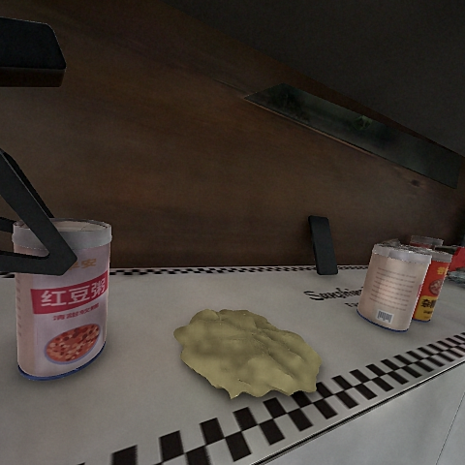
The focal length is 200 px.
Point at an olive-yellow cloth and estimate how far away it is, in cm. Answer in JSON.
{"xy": [236, 366], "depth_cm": 17.7}
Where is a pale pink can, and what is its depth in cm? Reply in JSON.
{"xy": [46, 336], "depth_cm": 14.6}
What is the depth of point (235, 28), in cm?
35.8
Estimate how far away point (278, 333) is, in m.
0.22
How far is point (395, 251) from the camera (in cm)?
28.2
